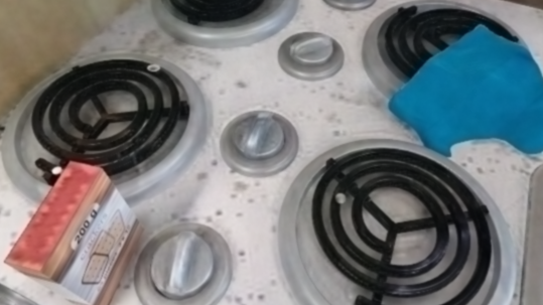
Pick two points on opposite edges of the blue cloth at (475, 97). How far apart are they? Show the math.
True size: about 9.4 cm
Endpoints: (434, 55), (530, 153)
Size in pixels = sqrt((530 - 434)^2 + (153 - 55)^2) = 137 px
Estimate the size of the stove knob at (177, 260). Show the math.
True size: about 3.4 cm
Endpoints: (161, 244), (204, 287)
Size in pixels = sqrt((204 - 161)^2 + (287 - 244)^2) = 61 px
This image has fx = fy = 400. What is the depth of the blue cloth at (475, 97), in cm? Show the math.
Distance from the camera = focal length * true size / size in pixels = 400 * 9.4 / 137 = 27.4 cm
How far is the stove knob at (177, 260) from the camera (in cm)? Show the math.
Distance from the camera = focal length * true size / size in pixels = 400 * 3.4 / 61 = 22.3 cm
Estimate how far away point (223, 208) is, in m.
0.248
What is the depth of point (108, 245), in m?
0.201
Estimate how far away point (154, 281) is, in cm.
21.1
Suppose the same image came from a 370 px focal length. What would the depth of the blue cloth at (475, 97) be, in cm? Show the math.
Distance from the camera = focal length * true size / size in pixels = 370 * 9.4 / 137 = 25.4 cm
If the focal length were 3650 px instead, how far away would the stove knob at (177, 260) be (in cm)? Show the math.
Distance from the camera = focal length * true size / size in pixels = 3650 * 3.4 / 61 = 203.4 cm
